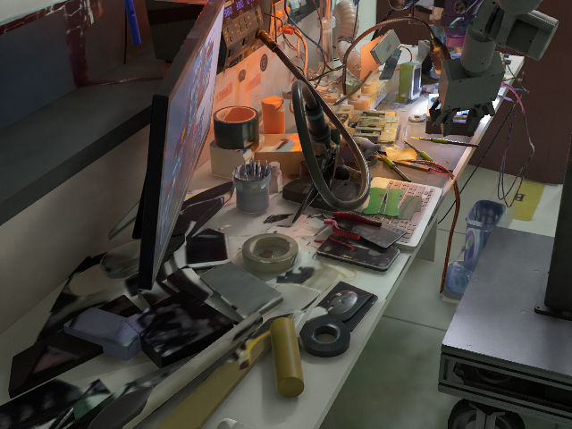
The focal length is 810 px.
> Which of these two is further from the camera: the hose at 302,84, the lamp at 387,54? Answer in a sentence.
The lamp sits farther back.
> what's the gap in depth from the yellow-olive flat bar at 192,414 to the surface at 472,424
Tell me briefly.
0.88 m.
> For the surface at 374,240 and the black tape roll at 312,348, how much farther from the camera is the first? Tell me briefly.
Looks like 0.26 m.
> From where the camera sits, does the surface at 151,171 lie nearer than the surface at 281,262? Yes or no?
Yes.
> If I'm looking through this camera, how far away is the surface at 433,77? Tell me briefly.
Approximately 2.27 m.
